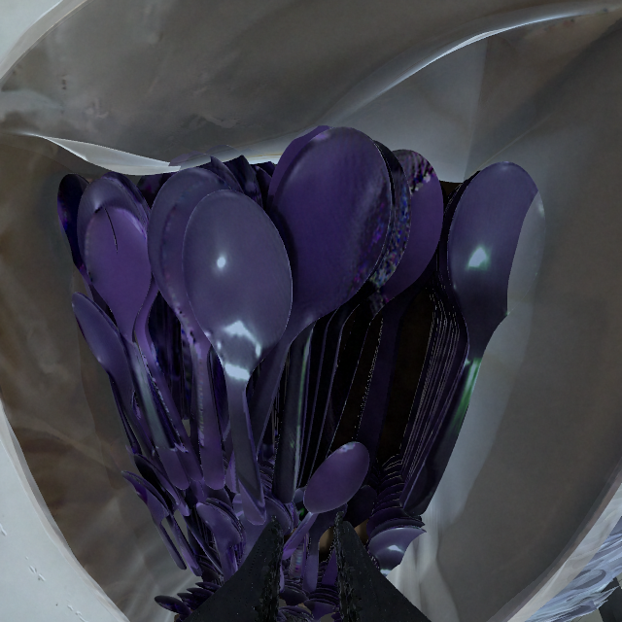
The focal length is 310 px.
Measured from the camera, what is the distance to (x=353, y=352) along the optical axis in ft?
0.364

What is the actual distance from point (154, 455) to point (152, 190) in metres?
0.131

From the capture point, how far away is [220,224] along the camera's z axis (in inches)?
2.92

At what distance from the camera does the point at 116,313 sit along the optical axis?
4.07 inches

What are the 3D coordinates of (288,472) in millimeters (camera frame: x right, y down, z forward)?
(-10, 68, 118)

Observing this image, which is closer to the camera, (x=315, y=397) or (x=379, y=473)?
(x=315, y=397)

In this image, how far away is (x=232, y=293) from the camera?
0.088 metres

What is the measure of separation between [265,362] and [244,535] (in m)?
0.144

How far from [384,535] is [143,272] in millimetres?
170

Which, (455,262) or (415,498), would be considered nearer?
(455,262)

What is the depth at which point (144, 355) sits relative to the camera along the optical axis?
11.0 cm

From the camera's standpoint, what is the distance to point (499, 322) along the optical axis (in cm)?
8.8

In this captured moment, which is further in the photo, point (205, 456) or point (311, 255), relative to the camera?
point (205, 456)

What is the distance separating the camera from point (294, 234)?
0.084 metres

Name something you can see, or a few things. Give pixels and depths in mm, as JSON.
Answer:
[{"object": "purple spoon", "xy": [235, 243], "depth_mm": 78}]

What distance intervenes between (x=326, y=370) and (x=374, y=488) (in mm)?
108

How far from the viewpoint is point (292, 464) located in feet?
0.378

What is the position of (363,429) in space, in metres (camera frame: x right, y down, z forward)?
(0.023, 0.052, 0.128)
